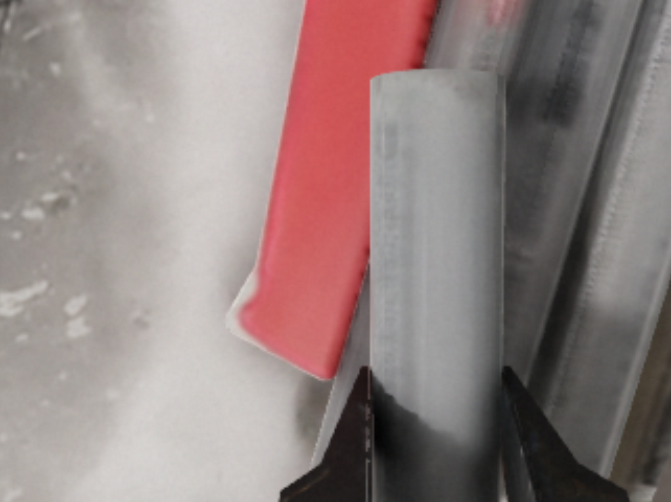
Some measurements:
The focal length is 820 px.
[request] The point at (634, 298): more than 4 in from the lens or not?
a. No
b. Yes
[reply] b
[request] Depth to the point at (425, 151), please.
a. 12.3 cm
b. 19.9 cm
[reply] a
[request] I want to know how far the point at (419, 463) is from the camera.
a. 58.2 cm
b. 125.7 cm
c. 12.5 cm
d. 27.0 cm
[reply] c
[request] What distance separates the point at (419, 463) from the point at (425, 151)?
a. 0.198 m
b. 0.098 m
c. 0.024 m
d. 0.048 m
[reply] d
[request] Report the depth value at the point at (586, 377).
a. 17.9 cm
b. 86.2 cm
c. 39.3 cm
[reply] a
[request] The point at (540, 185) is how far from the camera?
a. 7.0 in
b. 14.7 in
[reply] a
